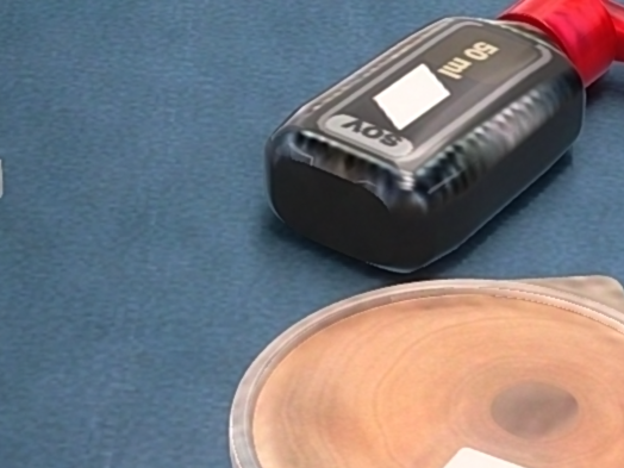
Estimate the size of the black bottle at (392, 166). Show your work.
Actual span: about 7.8 cm
Endpoints: (296, 231), (564, 53)
Span in the image = sqrt((564 - 296)^2 + (231 - 53)^2) = 322 px
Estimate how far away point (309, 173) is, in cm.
58.5
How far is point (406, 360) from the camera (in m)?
0.473
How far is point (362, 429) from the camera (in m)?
0.457
